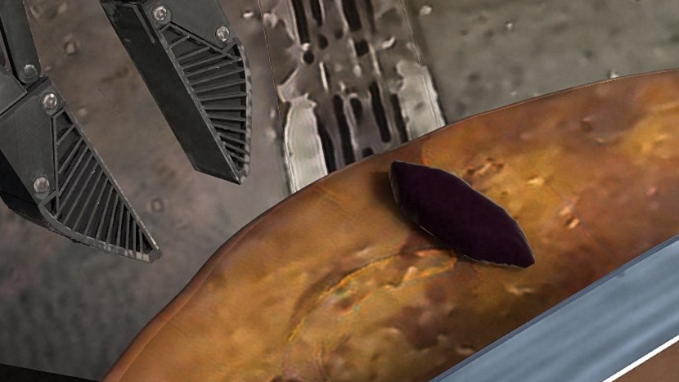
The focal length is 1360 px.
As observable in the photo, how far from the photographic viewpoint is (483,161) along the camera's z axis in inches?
22.40

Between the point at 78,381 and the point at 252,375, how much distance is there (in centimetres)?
70.4

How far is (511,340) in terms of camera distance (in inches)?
17.19

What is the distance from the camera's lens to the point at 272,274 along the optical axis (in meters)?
0.553

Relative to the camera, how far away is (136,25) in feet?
1.351

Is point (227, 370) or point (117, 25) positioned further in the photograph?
point (227, 370)

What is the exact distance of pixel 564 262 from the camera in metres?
0.531

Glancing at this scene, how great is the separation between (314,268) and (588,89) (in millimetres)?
142

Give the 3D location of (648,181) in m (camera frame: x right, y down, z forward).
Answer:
(0.124, -0.004, 0.548)

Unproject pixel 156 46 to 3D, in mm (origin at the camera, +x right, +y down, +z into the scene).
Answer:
(-56, -44, 414)

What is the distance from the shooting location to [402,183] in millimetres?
550

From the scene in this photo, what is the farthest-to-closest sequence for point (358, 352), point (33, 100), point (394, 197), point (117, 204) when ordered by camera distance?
1. point (394, 197)
2. point (358, 352)
3. point (117, 204)
4. point (33, 100)

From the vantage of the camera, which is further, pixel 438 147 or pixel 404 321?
pixel 438 147

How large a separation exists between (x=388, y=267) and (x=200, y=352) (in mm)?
81

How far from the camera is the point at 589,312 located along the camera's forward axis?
438 millimetres

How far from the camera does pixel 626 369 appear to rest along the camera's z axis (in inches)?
16.56

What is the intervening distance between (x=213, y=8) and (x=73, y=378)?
83.3cm

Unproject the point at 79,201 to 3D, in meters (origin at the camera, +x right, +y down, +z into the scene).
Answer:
(-0.077, 0.003, 0.405)

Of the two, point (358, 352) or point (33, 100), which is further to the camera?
point (358, 352)

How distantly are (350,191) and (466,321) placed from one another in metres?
0.083

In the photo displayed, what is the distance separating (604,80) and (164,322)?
8.38 inches

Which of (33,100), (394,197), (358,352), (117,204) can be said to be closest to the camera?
(33,100)

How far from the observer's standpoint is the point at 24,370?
1214mm
